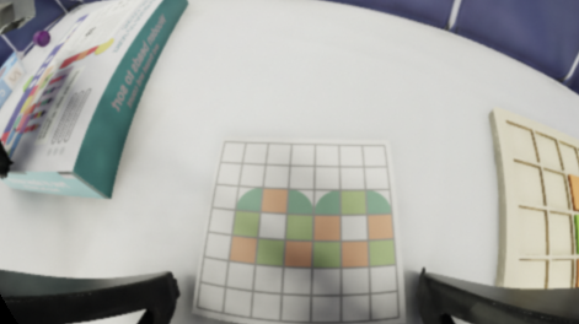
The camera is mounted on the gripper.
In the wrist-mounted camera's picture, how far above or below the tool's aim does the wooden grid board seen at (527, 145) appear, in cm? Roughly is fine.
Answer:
5 cm up.
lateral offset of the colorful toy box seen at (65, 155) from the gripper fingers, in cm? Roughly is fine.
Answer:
12 cm left.
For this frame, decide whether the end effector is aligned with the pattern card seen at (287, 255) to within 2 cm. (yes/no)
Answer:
Yes.
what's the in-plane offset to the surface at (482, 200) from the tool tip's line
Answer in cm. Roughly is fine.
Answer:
10 cm right, 2 cm up.
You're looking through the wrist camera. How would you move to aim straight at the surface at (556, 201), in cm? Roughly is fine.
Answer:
16 cm right, 2 cm up.
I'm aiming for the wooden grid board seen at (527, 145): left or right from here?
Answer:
Right.
